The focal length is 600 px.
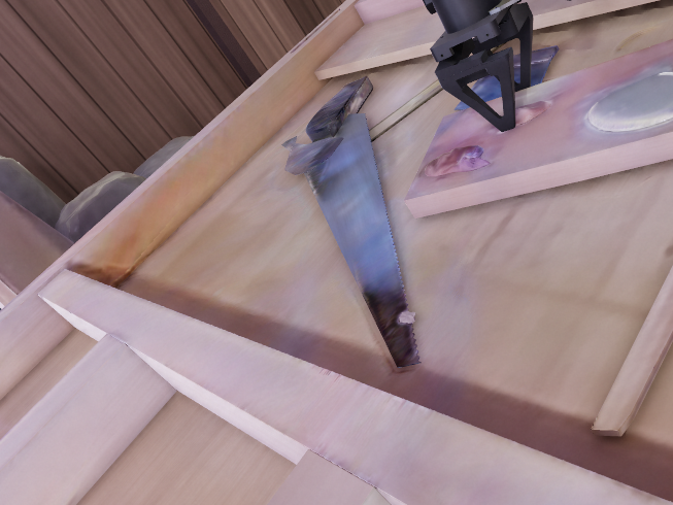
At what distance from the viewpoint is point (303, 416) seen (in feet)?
1.170

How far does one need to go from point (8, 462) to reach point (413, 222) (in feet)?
1.354

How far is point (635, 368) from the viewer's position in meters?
0.334

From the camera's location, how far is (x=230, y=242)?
31.73 inches

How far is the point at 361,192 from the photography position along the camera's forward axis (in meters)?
0.685

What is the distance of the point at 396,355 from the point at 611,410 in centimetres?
17.2

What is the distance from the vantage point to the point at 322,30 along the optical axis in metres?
1.093

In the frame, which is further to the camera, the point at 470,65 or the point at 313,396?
the point at 470,65

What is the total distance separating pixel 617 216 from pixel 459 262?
5.07 inches

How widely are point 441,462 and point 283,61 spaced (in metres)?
0.918

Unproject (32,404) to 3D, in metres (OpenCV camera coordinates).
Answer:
(-0.379, 0.190, 0.770)

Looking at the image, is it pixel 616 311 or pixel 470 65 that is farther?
pixel 470 65

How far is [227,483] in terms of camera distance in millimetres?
463

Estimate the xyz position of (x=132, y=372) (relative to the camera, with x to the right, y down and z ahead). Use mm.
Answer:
(-190, 112, 573)

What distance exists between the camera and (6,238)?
1451mm

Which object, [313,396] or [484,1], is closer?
[313,396]

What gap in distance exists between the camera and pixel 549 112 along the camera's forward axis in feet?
1.792

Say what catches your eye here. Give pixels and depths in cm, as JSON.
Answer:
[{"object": "yellowish strip", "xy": [428, 94], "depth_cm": 80.3}, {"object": "pinkish wooden board", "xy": [597, 123], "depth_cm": 48.6}, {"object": "thin wooden stick", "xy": [642, 360], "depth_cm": 33.5}, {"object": "blue bladed hand saw", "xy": [352, 182], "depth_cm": 71.4}]
